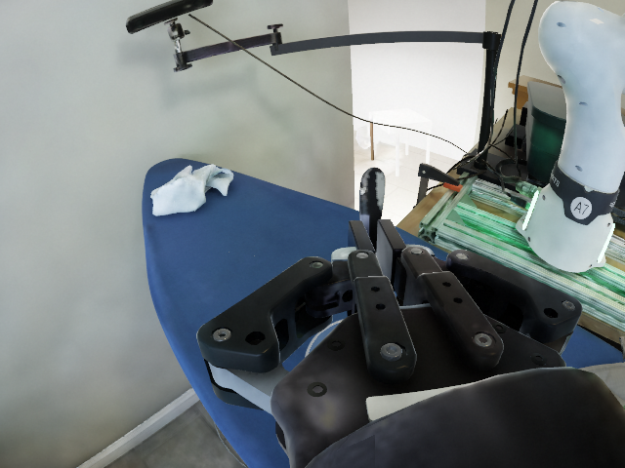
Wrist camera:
[request] How far is the point at (20, 225) from me, looking through this camera, in millimeters? Tell me briefly.
[reply] 489 mm.
[request] the depth at the white cloth @ (175, 195), in millimeters? Tell me briefly.
[reply] Somewhere near 477 mm.
[request] How far away from the viewer does the point at (253, 164) sit, in millimeters? Tell me briefly.
[reply] Around 909 mm.
[request] Please tell me the depth of the point at (109, 128) as seen from the camera. In millimeters, please. Tell me briefly.
[reply] Roughly 573 mm.
[request] Depth-wise, the point at (332, 66) or the point at (70, 71): which comes first? Tell me briefly.
[reply] The point at (70, 71), by the look of it.
[request] What's the z-distance of the point at (342, 266) from the camera, in millimeters? Tell me briefly.
[reply] 129 mm or so.
